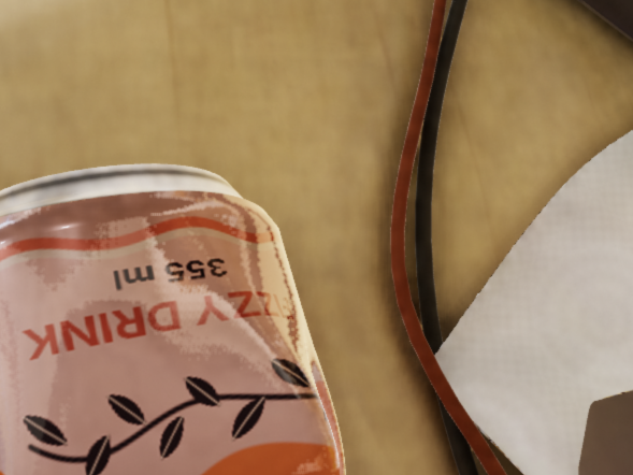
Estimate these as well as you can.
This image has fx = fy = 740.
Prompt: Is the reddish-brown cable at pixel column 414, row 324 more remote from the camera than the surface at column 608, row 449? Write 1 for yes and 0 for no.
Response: 1

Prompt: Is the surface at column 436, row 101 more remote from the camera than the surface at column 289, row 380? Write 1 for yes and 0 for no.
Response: 1

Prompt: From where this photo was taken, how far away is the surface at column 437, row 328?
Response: It's 7.2 inches away.

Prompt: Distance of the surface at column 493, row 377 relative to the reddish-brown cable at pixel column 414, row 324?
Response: roughly 0.9 inches

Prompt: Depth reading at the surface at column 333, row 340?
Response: I'd say 7.3 inches.

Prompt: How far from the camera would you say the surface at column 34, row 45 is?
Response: Somewhere near 8.1 inches.

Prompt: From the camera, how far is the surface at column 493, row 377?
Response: Roughly 7.1 inches from the viewpoint.

